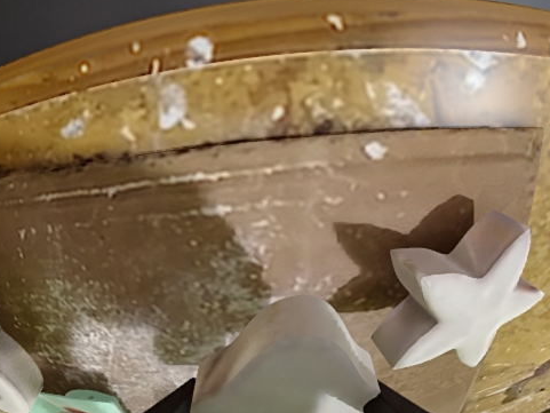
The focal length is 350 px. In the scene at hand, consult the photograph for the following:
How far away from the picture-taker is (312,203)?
4.68 inches

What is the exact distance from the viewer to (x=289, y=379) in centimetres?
7.1

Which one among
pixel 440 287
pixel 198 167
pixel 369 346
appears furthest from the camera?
pixel 369 346

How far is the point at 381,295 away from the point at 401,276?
0.105 ft

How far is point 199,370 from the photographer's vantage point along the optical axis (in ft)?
0.279

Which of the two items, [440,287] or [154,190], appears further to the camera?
[154,190]

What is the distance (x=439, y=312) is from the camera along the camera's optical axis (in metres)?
0.098

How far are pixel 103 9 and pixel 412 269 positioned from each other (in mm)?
199

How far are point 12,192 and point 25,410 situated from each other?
99mm

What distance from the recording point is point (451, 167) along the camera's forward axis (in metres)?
0.113

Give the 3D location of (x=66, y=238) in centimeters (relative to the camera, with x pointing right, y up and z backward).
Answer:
(-8.5, -1.3, -12.6)

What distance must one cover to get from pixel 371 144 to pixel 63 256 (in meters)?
0.129

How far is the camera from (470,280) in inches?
3.78

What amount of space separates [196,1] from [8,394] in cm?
21.0

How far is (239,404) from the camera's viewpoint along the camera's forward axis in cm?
7.5

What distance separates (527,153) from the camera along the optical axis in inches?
4.34

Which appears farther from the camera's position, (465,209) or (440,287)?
(465,209)

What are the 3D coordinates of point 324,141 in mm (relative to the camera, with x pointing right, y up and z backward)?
(16, 21, -110)

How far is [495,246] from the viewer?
0.099 metres

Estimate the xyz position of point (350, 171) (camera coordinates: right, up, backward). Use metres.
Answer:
(0.025, 0.012, -0.114)

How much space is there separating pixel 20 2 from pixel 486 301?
284 mm

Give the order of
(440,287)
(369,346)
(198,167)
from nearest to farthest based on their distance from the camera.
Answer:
(440,287), (198,167), (369,346)

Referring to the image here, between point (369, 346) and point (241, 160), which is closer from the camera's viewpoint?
point (241, 160)
